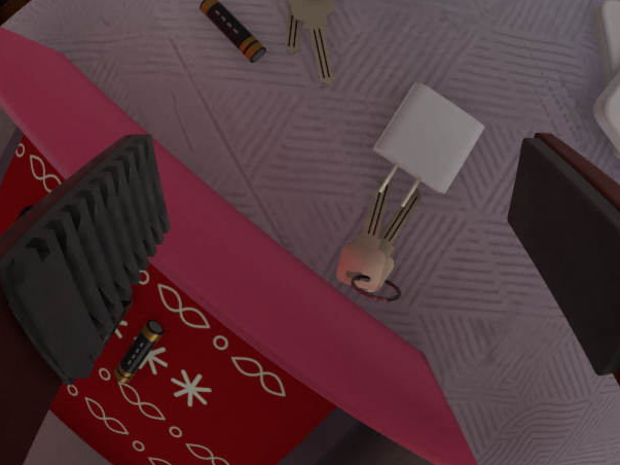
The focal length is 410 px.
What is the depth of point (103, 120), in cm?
15.8
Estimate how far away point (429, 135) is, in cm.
18.2
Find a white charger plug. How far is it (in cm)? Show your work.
Position in the image: (418, 138)
Edge pixels: (385, 127), (457, 173)
Size in pixels = √((457 − 385)² + (173 − 127)²) = 85 px
Physical size ≈ 3.9 cm
Depth = focal length × physical size ÷ size in pixels = 410 × 3.9 ÷ 85 = 18.8 cm
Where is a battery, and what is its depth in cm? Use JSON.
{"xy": [132, 356], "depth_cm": 18.9}
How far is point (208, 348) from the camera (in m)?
0.20
